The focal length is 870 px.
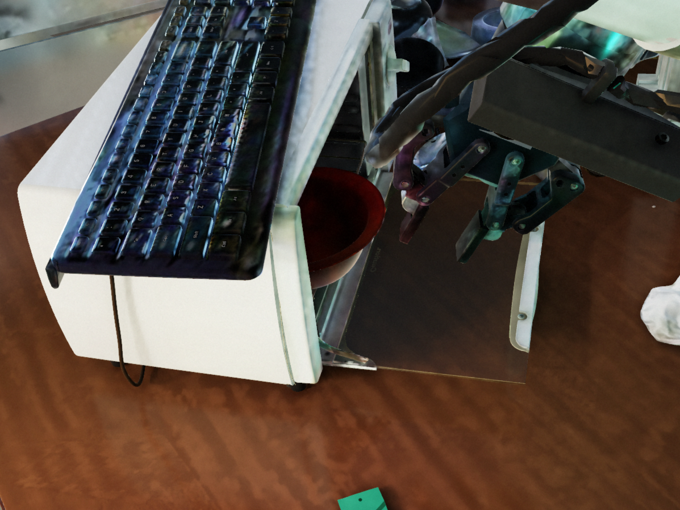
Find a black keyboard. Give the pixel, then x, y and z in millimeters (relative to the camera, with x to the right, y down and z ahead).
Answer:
[236,84], at (-86, -140, 719)

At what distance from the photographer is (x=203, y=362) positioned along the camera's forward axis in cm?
72.9

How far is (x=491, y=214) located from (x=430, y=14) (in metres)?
0.640

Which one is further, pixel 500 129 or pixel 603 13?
pixel 500 129

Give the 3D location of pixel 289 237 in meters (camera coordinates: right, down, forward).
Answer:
(-0.036, -0.013, 0.622)

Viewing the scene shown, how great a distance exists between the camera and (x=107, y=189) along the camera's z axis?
2.023ft

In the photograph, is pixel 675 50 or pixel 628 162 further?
pixel 628 162

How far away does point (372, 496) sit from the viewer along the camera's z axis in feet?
2.173

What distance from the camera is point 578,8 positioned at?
0.314 metres

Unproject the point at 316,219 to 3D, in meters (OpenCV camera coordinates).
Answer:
(-0.022, -0.033, 0.802)

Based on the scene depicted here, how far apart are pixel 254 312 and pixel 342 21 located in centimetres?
32.0

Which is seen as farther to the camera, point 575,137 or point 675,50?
point 575,137

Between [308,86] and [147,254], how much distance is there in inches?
9.79

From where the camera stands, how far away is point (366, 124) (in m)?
0.907

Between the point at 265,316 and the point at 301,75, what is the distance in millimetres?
224

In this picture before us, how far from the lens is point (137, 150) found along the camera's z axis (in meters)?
0.653

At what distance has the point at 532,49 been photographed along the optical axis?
0.474 metres

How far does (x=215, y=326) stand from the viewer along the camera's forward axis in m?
0.691
